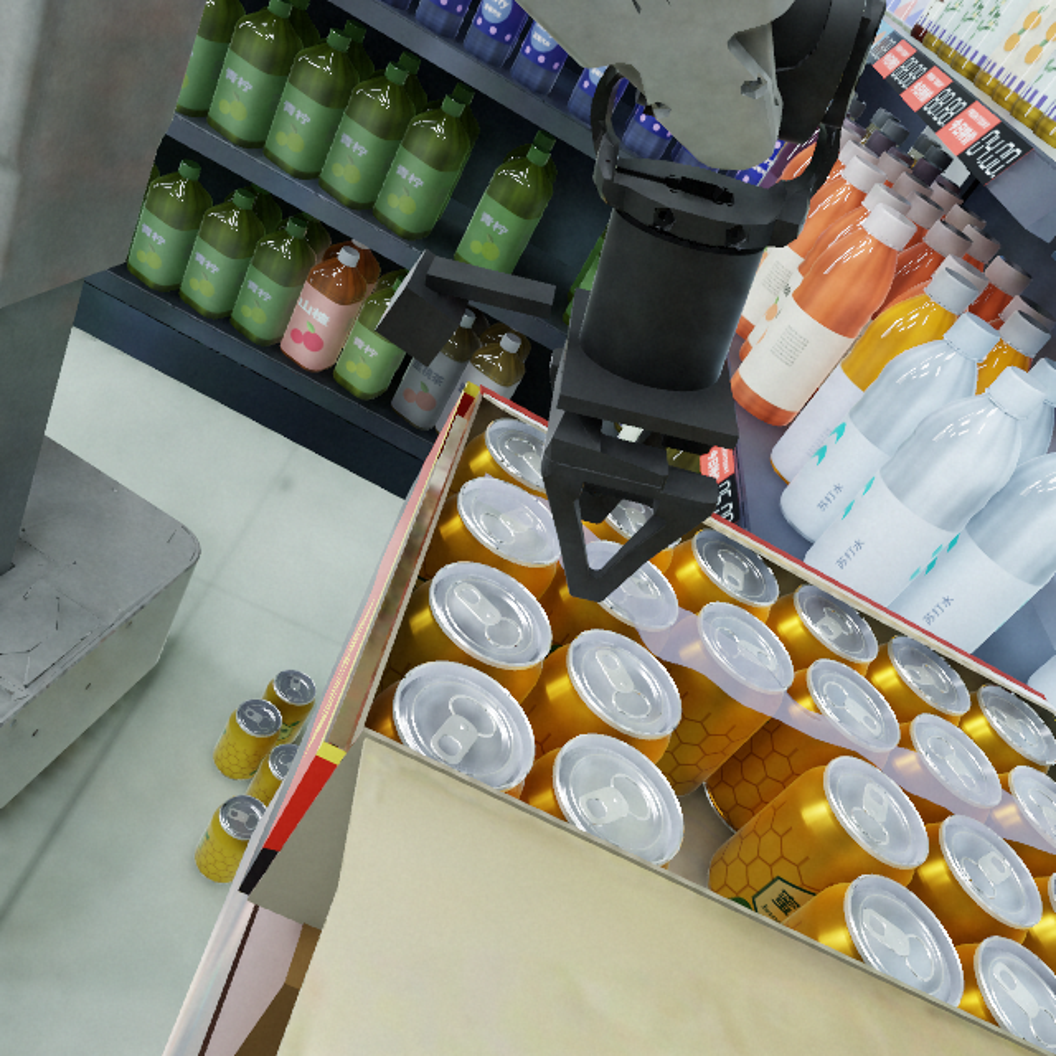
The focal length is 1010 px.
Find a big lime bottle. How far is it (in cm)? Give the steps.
Location: (381, 129)
Edge pixels: (338, 201), (401, 64)
Size in pixels = sqrt((401 - 338)^2 + (201 - 64)^2) = 151 px
True size ≈ 22.6 cm
Depth = focal length * true size / size in pixels = 1010 * 22.6 / 151 = 151.2 cm
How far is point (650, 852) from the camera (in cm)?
37.2
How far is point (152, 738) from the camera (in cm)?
125.7
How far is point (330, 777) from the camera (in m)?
0.338
